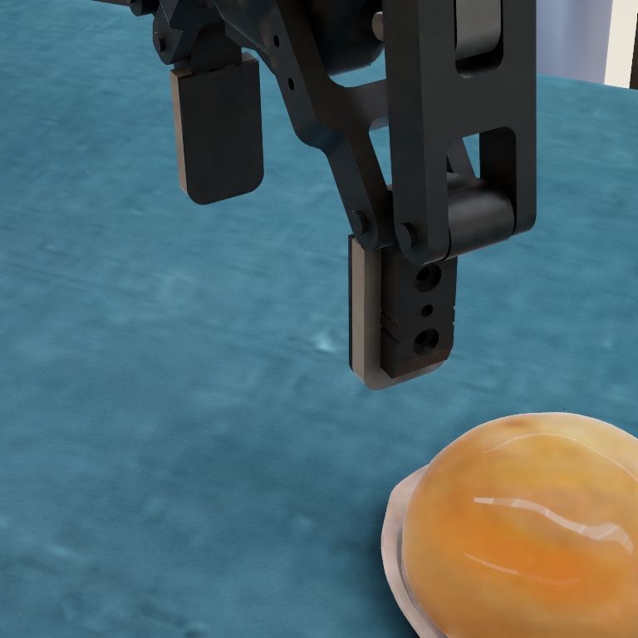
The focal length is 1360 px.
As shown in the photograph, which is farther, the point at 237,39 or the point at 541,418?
the point at 541,418

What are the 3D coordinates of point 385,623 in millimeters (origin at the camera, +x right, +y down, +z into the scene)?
(17, 78, 347)

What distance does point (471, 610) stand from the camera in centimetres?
31.8

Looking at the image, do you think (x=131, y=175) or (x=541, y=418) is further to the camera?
(x=131, y=175)

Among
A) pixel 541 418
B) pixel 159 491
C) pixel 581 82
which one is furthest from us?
pixel 581 82

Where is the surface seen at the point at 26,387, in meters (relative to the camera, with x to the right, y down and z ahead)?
(-0.093, 0.022, 0.431)

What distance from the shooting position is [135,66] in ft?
2.061

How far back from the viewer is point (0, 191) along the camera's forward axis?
535 millimetres

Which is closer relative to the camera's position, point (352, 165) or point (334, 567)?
point (352, 165)

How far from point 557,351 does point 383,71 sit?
0.221 meters

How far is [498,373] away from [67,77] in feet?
0.937

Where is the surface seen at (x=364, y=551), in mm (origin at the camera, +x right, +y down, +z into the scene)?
(12, 63, 368)

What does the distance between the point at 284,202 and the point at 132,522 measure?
0.590 ft

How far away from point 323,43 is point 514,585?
131 millimetres

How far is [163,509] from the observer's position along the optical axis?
1.258 feet

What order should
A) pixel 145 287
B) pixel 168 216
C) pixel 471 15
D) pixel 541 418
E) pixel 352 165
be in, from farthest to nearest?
pixel 168 216
pixel 145 287
pixel 541 418
pixel 352 165
pixel 471 15

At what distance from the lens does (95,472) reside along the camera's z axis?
397 mm

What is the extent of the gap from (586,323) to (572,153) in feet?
0.392

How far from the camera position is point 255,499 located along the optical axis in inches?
15.19

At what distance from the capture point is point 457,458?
1.112 ft

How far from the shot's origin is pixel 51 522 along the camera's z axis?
1.247 feet

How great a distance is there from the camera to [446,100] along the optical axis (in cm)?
23.6

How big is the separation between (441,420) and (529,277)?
86mm
